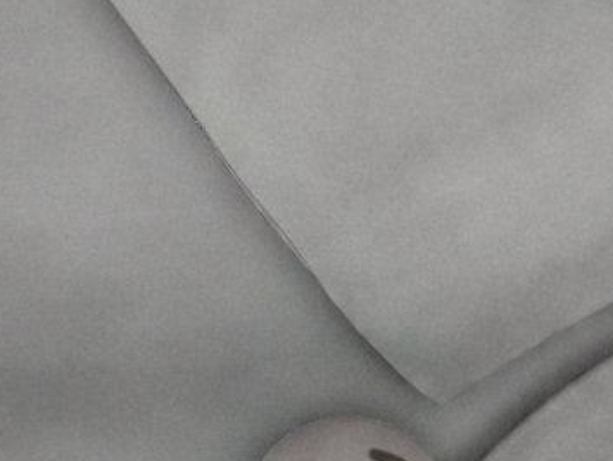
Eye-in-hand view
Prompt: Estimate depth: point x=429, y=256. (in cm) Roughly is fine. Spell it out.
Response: Eleven centimetres

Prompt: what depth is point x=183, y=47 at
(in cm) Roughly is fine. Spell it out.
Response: Eleven centimetres

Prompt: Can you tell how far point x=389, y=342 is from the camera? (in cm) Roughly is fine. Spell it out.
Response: Twelve centimetres

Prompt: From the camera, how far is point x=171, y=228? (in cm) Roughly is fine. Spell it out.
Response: Twelve centimetres

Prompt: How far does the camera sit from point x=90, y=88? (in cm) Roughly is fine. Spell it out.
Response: Twelve centimetres

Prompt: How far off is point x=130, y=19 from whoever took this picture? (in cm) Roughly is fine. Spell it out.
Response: Ten centimetres

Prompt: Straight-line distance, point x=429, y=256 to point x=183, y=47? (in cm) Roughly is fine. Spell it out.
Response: Five centimetres

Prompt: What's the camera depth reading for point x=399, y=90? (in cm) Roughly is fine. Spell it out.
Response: Ten centimetres

